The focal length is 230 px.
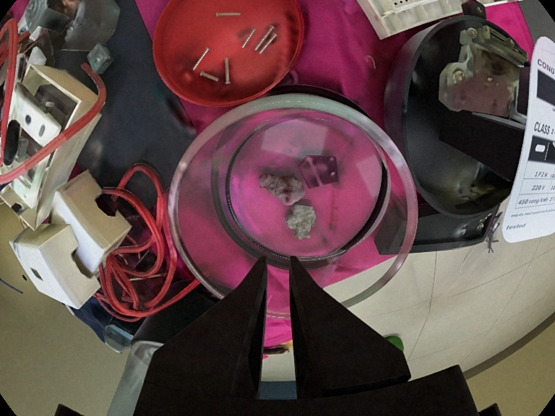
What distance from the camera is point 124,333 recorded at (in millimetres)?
249

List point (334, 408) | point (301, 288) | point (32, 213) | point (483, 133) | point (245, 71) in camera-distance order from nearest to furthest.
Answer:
point (334, 408), point (301, 288), point (483, 133), point (245, 71), point (32, 213)

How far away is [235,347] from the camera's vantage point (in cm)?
4.4

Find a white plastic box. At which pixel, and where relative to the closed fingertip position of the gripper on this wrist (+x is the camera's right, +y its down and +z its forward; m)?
(53, 274), offset (-0.225, 0.039, 0.033)

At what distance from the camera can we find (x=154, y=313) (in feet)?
0.630

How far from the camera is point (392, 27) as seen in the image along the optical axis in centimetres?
11.4

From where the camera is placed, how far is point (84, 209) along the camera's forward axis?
17.2 centimetres

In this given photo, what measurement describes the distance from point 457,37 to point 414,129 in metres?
0.081

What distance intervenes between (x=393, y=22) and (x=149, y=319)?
0.338 metres

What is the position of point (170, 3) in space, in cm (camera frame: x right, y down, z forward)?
(-7.6, -14.7, 10.5)

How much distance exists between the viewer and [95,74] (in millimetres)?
128

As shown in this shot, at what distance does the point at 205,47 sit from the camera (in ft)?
0.433

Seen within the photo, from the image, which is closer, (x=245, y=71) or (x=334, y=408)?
(x=334, y=408)

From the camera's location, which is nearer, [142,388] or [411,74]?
[142,388]

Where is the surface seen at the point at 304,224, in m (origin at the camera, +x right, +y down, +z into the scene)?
(0.023, 0.014, 0.191)

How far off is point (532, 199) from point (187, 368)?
0.480 feet

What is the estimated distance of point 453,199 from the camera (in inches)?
6.47

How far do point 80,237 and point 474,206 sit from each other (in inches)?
14.81

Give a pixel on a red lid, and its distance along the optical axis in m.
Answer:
[179, 52], 0.133 m
